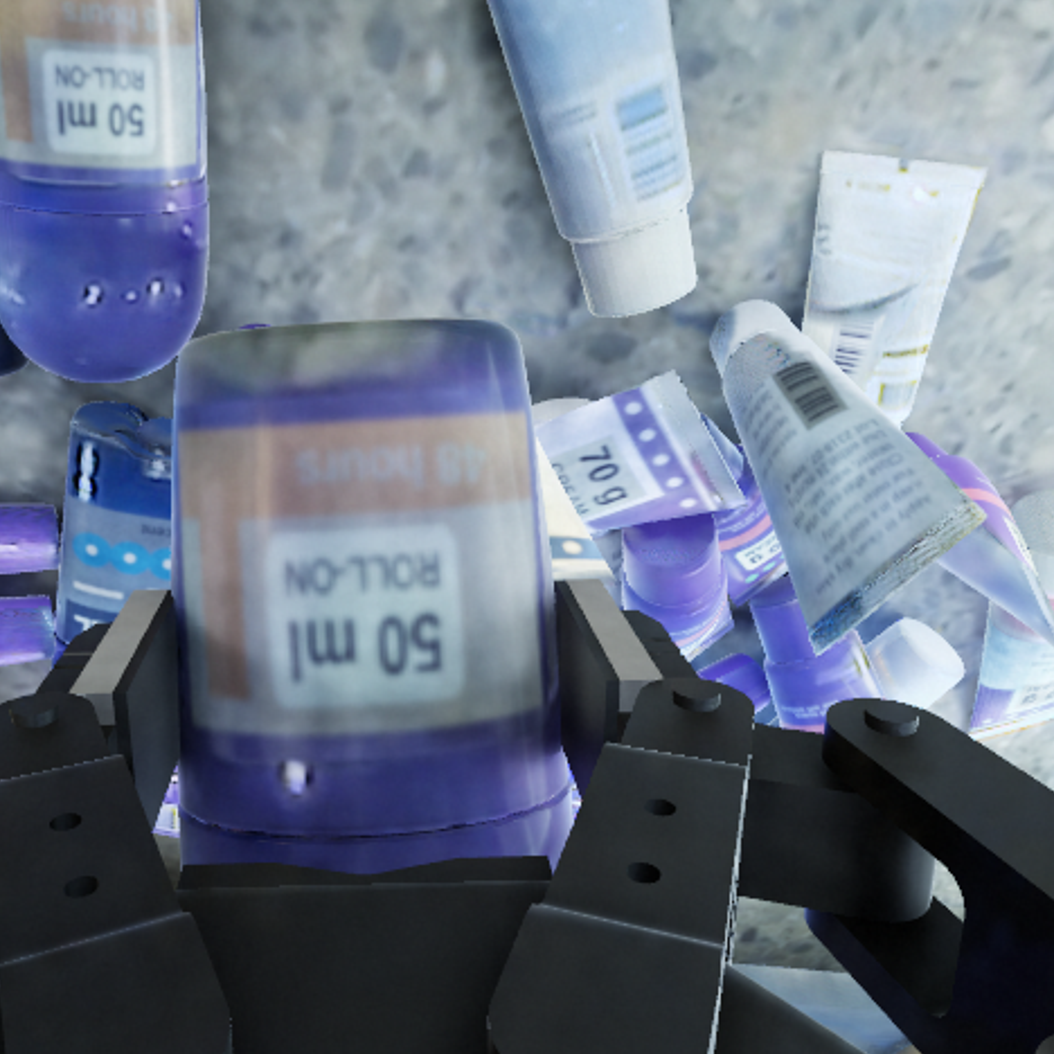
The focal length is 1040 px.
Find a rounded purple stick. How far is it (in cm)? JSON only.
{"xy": [350, 492], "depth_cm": 13.3}
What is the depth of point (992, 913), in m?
0.09
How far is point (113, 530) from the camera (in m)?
0.32
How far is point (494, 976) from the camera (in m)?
0.07
